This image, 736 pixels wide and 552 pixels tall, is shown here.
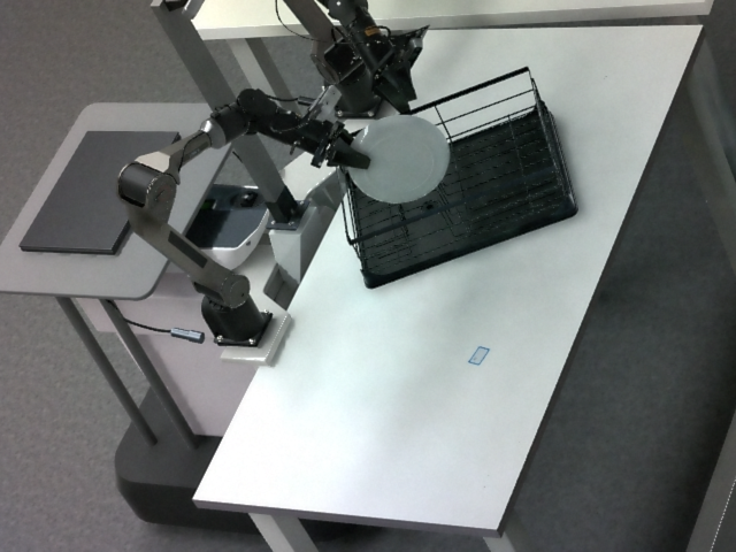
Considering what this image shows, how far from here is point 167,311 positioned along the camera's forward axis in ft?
15.506

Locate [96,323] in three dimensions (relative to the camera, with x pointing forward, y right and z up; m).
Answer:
(4.866, -0.554, -0.097)

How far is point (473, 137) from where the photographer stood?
178.58 inches

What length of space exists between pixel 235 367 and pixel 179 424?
26.6 cm

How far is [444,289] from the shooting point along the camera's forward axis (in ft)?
14.118

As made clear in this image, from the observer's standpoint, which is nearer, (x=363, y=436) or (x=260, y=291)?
(x=363, y=436)

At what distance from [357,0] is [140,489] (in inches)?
50.30

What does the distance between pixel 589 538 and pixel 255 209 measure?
0.939 metres

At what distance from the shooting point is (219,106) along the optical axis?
13.876ft

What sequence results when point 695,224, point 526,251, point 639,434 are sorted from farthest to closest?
point 695,224
point 639,434
point 526,251

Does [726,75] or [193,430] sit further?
[726,75]

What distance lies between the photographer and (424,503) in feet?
13.025

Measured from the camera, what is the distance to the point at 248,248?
15.197ft

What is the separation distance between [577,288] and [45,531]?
1702 mm

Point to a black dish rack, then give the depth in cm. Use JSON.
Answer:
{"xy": [482, 193], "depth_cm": 425.1}

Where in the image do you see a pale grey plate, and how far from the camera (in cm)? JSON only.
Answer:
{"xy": [397, 168], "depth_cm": 423.6}

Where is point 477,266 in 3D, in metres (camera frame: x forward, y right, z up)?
(4.312, 0.199, 0.018)

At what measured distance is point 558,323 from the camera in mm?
4138

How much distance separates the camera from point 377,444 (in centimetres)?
410.2
